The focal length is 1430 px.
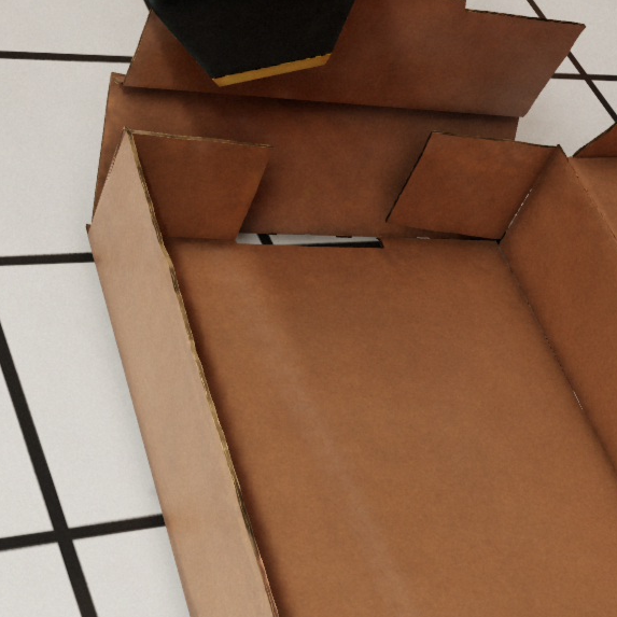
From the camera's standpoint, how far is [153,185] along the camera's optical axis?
447mm

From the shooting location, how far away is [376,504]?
16.59 inches

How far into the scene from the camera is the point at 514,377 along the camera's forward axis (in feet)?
1.575

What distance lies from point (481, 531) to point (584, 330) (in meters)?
0.090

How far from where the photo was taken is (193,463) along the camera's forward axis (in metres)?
0.374

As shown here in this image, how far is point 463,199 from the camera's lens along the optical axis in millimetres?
505

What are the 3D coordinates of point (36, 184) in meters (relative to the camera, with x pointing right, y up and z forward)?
(-0.088, 0.040, 0.472)

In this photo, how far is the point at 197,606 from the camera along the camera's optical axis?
0.370 metres

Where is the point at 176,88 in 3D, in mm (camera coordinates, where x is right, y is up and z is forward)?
(-41, 68, 449)

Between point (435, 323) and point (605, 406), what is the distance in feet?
0.210

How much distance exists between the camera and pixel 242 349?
447mm

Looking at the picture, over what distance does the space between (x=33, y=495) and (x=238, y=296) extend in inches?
4.14

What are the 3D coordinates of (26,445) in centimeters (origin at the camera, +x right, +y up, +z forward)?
(-7.7, -3.7, 39.9)

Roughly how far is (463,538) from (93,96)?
0.209 meters

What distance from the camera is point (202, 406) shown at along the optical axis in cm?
36.8

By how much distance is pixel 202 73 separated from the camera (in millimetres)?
446

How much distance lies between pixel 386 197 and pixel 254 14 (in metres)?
0.126

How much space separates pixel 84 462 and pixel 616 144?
21.5 centimetres
